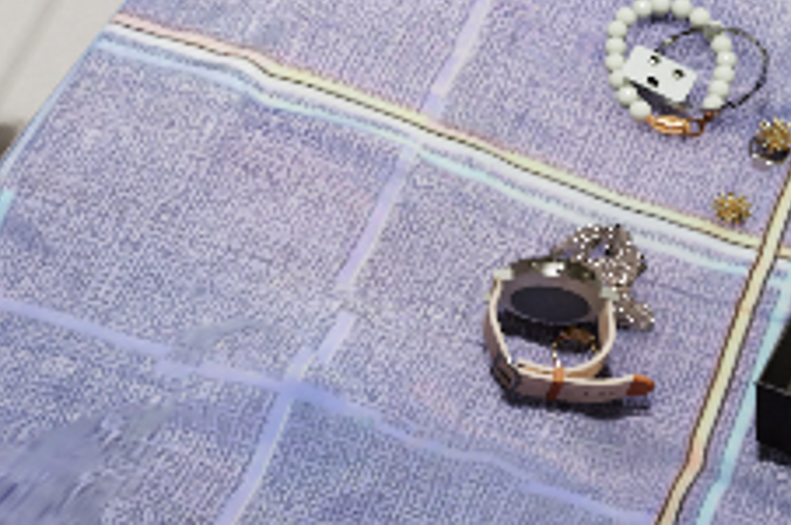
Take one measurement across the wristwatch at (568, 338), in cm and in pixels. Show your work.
Real size ≈ 5.7 cm
Edge pixels: (568, 259), (568, 402)
Apparent size = 402 - 259 = 143 px
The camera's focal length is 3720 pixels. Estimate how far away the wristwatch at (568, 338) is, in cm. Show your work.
Depth = focal length × real size / apparent size = 3720 × 5.7 / 143 = 148.3 cm
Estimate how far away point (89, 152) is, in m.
1.55
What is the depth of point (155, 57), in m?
1.59
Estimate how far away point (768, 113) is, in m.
1.62
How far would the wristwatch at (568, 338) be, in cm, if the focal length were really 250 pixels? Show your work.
Depth = focal length × real size / apparent size = 250 × 5.7 / 143 = 10.0 cm
